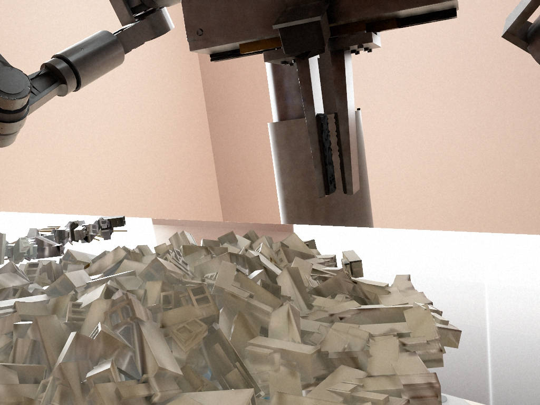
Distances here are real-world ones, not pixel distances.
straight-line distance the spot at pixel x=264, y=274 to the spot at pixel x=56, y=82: 84.0 cm
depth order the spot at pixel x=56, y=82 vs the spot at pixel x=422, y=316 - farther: the spot at pixel x=56, y=82
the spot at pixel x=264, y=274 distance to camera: 27.3 cm
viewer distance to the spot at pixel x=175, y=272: 24.9 cm
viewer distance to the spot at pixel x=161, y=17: 115.6 cm
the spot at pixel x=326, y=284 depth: 28.3 cm
